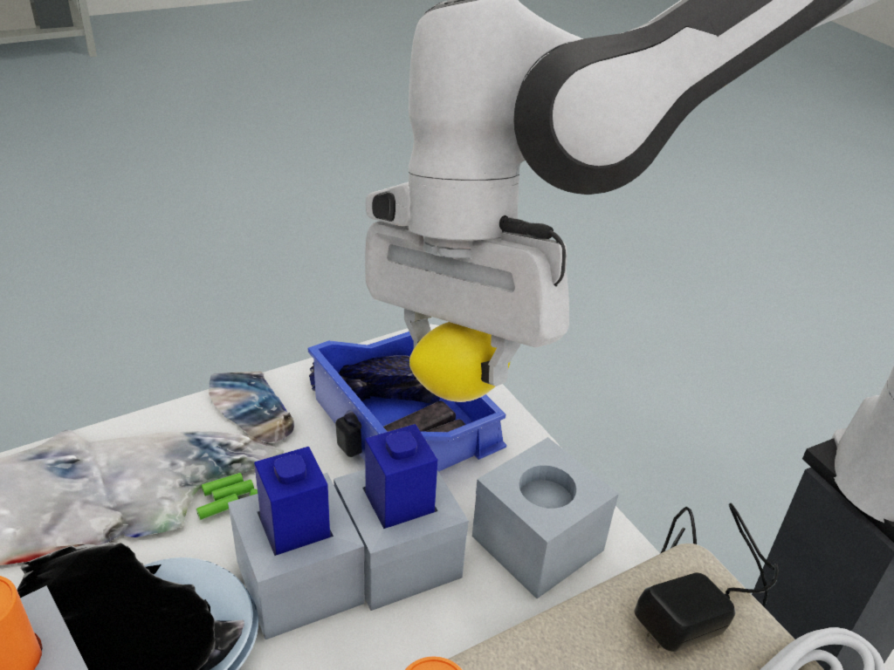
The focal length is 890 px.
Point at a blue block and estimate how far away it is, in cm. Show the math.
Location: (396, 475)
Endpoints: (388, 431), (413, 518)
Apparent size = √((413 − 388)² + (518 − 431)²) = 91 px
Real size ≈ 8.1 cm
Depth = focal length × real size / apparent size = 890 × 8.1 / 91 = 79.2 cm
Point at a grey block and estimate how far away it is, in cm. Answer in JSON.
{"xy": [549, 534], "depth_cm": 76.4}
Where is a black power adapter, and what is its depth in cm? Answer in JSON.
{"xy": [667, 603], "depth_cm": 69.8}
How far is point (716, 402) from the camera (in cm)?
213.2
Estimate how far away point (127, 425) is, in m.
0.957
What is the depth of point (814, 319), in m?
2.426
